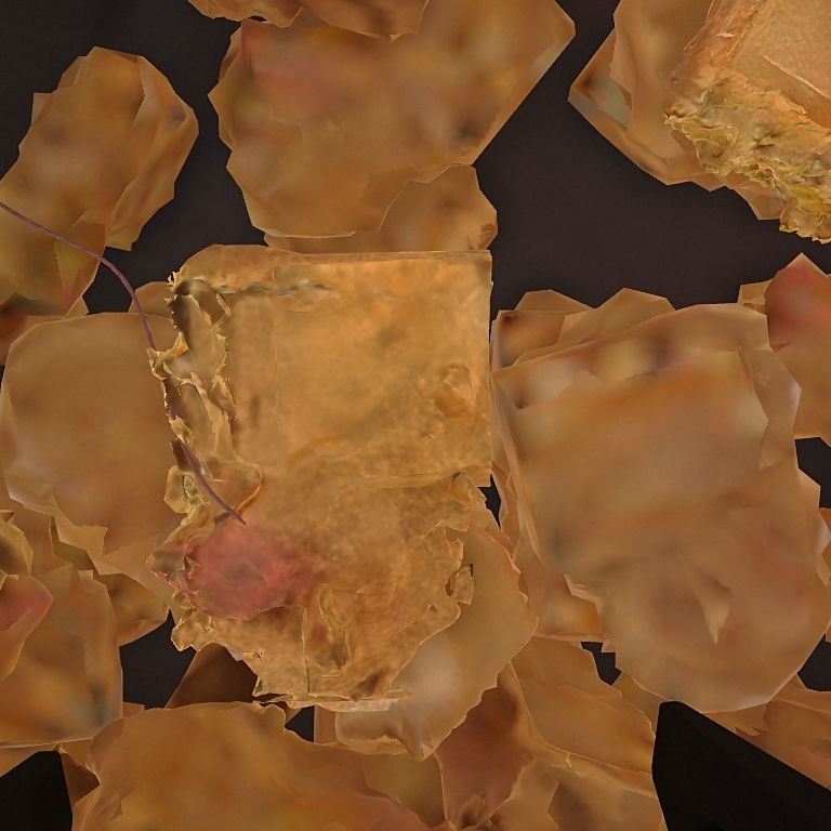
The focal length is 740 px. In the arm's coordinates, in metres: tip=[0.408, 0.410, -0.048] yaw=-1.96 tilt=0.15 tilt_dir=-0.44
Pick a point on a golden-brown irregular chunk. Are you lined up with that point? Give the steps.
Golden-brown irregular chunk: at (77, 163)
Where the gripper would land: (365, 606)
Gap right in the picture ~ -0.073 m
Gap up in the picture ~ 0.098 m
Picture right, in the arm's axes = (cos(yaw), sin(yaw)) = (cos(-1.96), sin(-1.96)) = (-0.379, -0.925)
Picture up, in the arm's axes = (-sin(yaw), cos(yaw)) = (0.925, -0.379)
Move = gap right * picture right + gap up * picture up = -0.073 * (-0.379, -0.925) + 0.098 * (0.925, -0.379) = (0.118, 0.030) m
Goal = tip + move = (0.408, 0.410) + (0.118, 0.030) = (0.526, 0.440) m
Length of the move = sqrt(0.118**2 + 0.030**2) = 0.122 m
Lined up (within 0.02 m)? 0.122 >= 0.02, so no
